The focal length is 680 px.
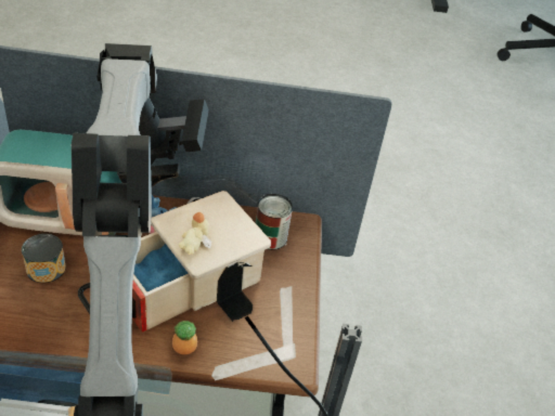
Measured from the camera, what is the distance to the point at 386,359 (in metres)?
1.89

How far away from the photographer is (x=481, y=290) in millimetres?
2109

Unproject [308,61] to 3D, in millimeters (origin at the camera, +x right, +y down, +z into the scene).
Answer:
(136, -646, 3007)

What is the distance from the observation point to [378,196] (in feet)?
7.83

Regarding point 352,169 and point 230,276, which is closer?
point 230,276

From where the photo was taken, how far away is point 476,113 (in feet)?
9.31

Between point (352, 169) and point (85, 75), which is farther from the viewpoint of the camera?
point (352, 169)

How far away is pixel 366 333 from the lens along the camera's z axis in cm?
194.4

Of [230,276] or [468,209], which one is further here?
[468,209]

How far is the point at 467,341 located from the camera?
1958 millimetres

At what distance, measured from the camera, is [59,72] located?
1143 millimetres

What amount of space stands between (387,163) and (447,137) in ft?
1.07

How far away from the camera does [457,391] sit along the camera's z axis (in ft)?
6.01

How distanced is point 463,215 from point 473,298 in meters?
0.38

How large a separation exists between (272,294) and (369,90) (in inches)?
73.96

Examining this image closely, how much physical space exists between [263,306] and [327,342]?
0.81m

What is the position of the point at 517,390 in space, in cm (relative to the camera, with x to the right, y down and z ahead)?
(65.1, 49.5, 185.4)
